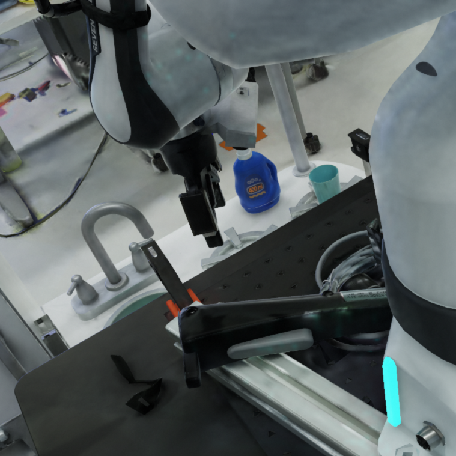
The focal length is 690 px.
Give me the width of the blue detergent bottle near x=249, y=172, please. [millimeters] 74mm
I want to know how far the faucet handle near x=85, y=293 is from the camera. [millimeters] 1086mm
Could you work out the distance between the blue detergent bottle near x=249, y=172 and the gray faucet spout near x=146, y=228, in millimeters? 199mm
